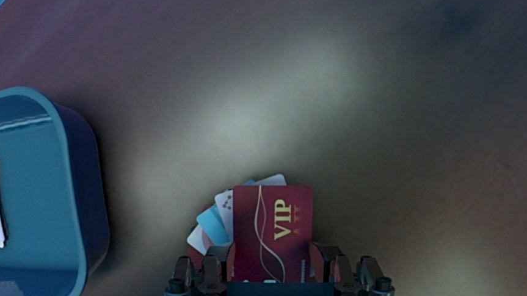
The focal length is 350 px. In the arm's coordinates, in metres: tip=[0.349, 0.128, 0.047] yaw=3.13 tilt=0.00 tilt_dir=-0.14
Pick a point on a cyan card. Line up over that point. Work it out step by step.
Cyan card: at (217, 237)
Spot straight below the gripper: (271, 237)
Gap right in the image ≈ -0.042 m
Gap up in the image ≈ -0.001 m
Image right, in the arm's axes = (cos(yaw), sin(yaw)) = (cos(3.13), sin(3.13)) = (-1.000, 0.012)
Image up, in the arm's axes = (-sin(yaw), cos(yaw)) = (-0.012, -1.000)
Move = gap right × image right + gap up × image up = -0.042 × (-1.000, 0.012) + (-0.001) × (-0.012, -1.000) = (0.042, 0.000) m
Goal = tip + move = (0.349, 0.128) + (0.042, 0.000) = (0.391, 0.128) m
Distance to move = √(0.042² + 0.000²) = 0.042 m
Already lined up (within 0.02 m)? 0.042 ≥ 0.02, so no
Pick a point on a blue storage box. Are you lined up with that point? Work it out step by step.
Blue storage box: at (38, 241)
Spot straight below the gripper: (271, 237)
Gap right in the image ≈ -0.211 m
Gap up in the image ≈ -0.020 m
Image right, in the arm's axes = (cos(yaw), sin(yaw)) = (cos(3.13), sin(3.13)) = (-1.000, 0.012)
Image up, in the arm's axes = (-sin(yaw), cos(yaw)) = (-0.012, -1.000)
Move = gap right × image right + gap up × image up = -0.211 × (-1.000, 0.012) + (-0.020) × (-0.012, -1.000) = (0.211, 0.017) m
Goal = tip + move = (0.349, 0.128) + (0.211, 0.017) = (0.560, 0.145) m
Distance to move = √(0.211² + 0.017²) = 0.212 m
Lined up (within 0.02 m)? 0.212 ≥ 0.02, so no
